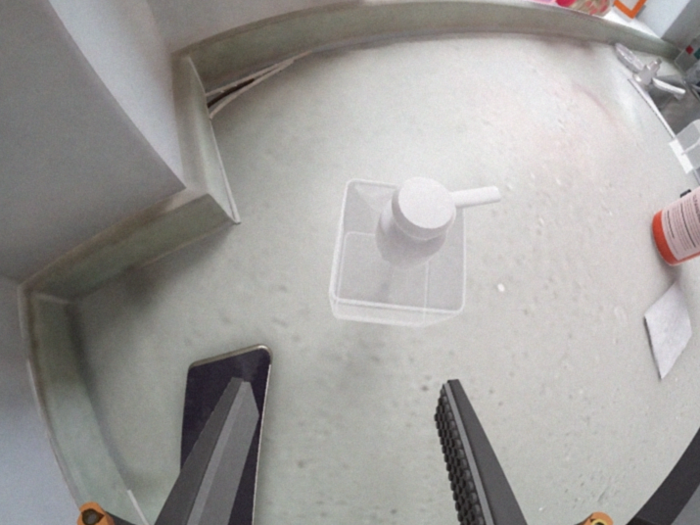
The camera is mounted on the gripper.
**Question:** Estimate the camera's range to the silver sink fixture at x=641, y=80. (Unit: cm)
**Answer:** Roughly 31.9 cm

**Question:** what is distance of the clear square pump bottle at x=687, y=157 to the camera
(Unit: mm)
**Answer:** Roughly 254 mm

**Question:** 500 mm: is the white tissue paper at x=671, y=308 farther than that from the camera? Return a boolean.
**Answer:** False

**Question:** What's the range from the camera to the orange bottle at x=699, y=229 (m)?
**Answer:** Roughly 0.163 m

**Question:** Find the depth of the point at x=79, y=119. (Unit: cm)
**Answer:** Roughly 8.9 cm

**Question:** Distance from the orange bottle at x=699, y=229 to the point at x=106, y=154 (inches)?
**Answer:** Roughly 18.8 in

